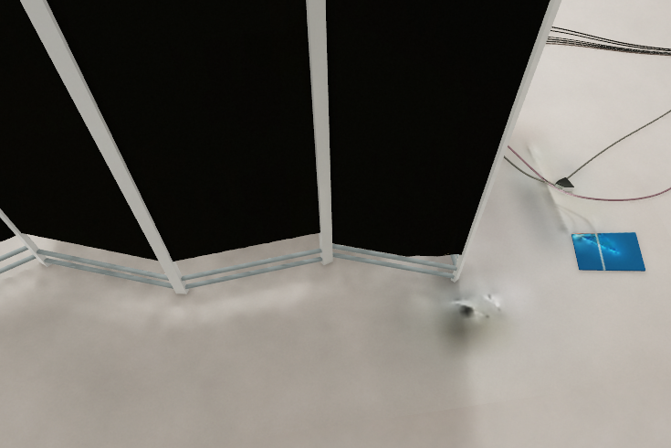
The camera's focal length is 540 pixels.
### From this vantage point, how far off is the flat blue rectangle?
~2.15 metres

### Give me a length estimate for the flat blue rectangle.
~0.26 metres

